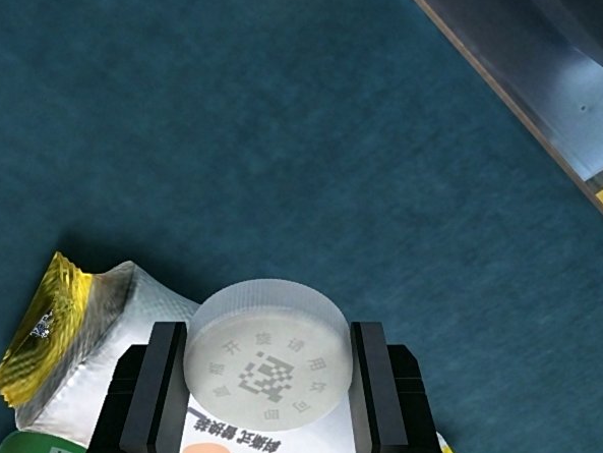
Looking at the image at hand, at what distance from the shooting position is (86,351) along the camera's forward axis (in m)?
0.27

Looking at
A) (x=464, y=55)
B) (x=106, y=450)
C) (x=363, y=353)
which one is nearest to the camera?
(x=106, y=450)

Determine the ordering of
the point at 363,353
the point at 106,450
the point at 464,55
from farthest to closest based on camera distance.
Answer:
the point at 464,55 → the point at 363,353 → the point at 106,450

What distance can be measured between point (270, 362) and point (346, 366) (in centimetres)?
1.7

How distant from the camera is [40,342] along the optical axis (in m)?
0.32

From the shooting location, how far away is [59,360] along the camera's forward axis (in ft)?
0.96

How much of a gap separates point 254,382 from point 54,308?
199mm

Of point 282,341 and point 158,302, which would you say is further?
point 158,302

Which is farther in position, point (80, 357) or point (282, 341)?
point (80, 357)

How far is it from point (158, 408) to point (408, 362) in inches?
2.14

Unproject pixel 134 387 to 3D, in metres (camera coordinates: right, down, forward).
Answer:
(-0.035, 0.034, 0.127)

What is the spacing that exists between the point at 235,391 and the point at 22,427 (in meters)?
0.19

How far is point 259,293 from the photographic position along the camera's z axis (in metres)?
0.14

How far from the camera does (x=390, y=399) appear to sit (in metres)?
0.12

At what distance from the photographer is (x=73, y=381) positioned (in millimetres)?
275

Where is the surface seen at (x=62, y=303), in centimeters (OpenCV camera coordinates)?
(-11.8, 3.8, 29.8)

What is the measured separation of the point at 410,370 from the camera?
13.3 centimetres

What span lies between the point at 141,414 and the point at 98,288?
16.3cm

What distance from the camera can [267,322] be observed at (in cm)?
13.2

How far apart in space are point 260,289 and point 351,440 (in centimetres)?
18.5

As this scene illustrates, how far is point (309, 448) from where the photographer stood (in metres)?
0.29

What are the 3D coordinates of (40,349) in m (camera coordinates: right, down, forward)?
(-0.136, 0.064, 0.313)

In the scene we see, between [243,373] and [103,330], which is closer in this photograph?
[243,373]
